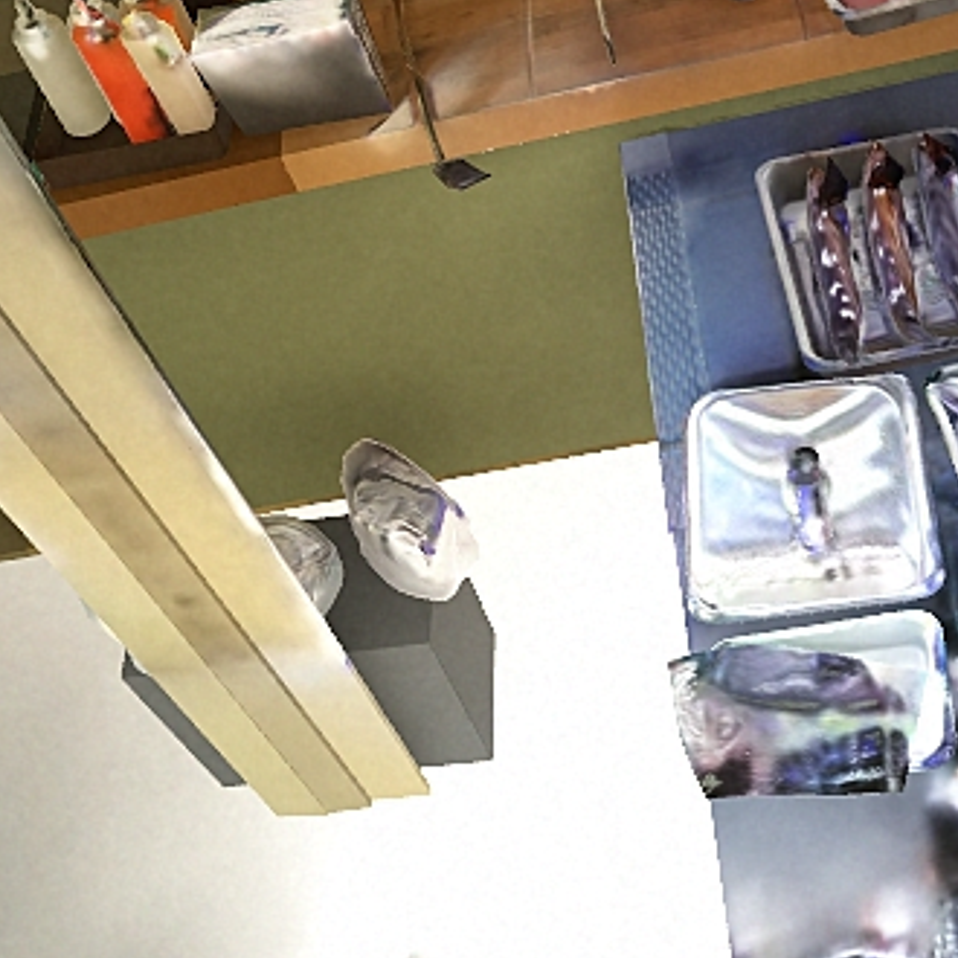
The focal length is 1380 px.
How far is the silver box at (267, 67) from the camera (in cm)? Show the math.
True size ~ 25.7 cm
Endpoints: (206, 81), (376, 43)
Size in pixels = sqrt((376 - 206)**2 + (81 - 43)**2) = 174 px
Depth = focal length * true size / size in pixels = 1380 * 25.7 / 174 = 203.8 cm
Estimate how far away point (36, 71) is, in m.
2.137
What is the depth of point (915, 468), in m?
1.624
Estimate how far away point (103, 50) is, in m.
1.997
